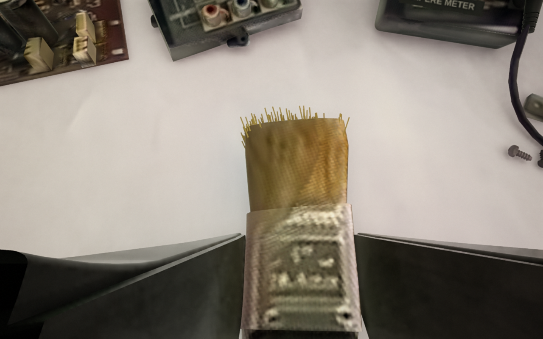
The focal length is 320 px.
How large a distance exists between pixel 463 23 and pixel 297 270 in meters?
0.155

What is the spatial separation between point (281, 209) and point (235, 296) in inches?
1.12

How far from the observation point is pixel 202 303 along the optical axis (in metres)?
0.040

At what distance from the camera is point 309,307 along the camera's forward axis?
78 mm

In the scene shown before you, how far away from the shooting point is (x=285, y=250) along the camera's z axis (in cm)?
8.4

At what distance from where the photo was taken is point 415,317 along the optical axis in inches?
2.07

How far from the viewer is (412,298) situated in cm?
5.3

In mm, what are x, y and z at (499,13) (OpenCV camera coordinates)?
(112, -77, 158)

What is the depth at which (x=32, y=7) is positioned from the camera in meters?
0.157

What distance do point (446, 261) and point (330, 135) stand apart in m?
0.061

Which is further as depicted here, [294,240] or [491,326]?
[294,240]

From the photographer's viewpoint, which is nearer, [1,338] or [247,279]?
[1,338]

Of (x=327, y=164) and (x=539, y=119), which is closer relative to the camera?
(x=327, y=164)

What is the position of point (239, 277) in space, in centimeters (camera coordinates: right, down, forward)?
(-0.7, 2.5, 7.4)

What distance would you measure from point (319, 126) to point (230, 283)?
0.058 m

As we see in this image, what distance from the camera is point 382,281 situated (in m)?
0.066

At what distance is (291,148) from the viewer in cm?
9.7
